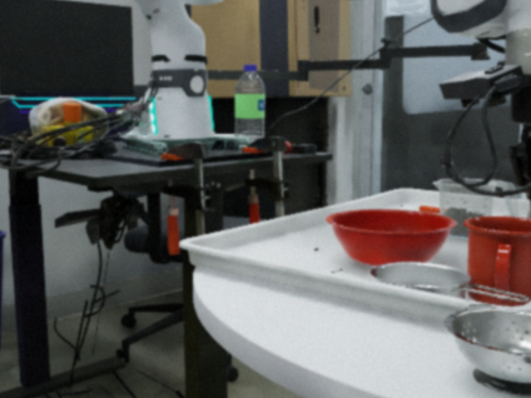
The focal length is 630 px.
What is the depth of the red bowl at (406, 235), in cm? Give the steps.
Real size ≈ 13.6 cm
Opposite edges: (335, 237), (448, 237)
Size in pixels = 448 − 335 = 113 px
Distance = focal length × real size ÷ size in pixels = 630 × 13.6 ÷ 113 = 75.8 cm
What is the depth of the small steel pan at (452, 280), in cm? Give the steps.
Real size ≈ 16.4 cm
Opposite edges: (375, 266), (528, 297)
Size in pixels = √((528 − 375)² + (297 − 266)²) = 156 px
Distance = focal length × real size ÷ size in pixels = 630 × 16.4 ÷ 156 = 66.2 cm
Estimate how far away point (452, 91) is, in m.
0.73
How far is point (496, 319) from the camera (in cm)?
52.7
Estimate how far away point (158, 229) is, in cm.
214.3
